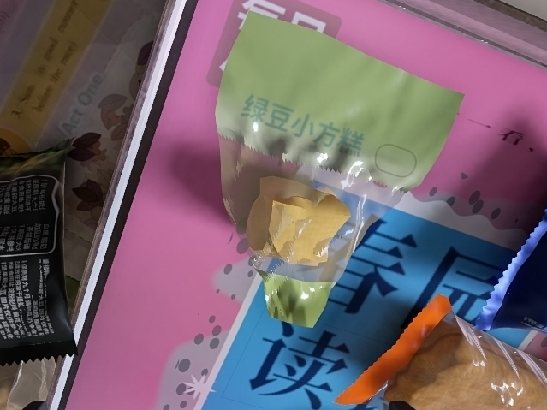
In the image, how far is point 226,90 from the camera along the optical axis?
143 millimetres

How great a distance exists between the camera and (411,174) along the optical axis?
6.28 inches

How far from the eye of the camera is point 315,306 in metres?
0.162

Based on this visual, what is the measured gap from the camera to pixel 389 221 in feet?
0.573

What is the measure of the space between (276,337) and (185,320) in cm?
3.8

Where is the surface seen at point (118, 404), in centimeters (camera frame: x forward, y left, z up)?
(19.5, 6.8, -8.7)

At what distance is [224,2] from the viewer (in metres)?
0.137

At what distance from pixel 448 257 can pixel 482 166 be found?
0.036 metres

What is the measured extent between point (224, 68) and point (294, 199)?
46mm

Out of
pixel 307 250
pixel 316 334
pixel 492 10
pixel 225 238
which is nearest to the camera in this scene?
pixel 492 10

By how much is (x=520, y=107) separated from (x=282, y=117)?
8.0 cm

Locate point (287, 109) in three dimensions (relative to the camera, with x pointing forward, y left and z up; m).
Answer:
(0.147, -0.004, 0.031)

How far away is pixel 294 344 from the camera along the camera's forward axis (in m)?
0.192

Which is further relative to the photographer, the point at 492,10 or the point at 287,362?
the point at 287,362

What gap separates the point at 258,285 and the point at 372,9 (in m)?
0.104

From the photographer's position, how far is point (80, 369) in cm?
18.5

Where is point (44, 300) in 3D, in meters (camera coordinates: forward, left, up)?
(0.133, 0.070, -0.029)

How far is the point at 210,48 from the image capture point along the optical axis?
142 mm

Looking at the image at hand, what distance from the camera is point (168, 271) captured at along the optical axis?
172 millimetres

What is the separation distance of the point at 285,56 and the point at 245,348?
117mm

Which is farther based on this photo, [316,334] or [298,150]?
[316,334]

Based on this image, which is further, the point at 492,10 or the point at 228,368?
the point at 228,368

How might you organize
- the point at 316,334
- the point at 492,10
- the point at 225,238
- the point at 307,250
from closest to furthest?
the point at 492,10
the point at 307,250
the point at 225,238
the point at 316,334
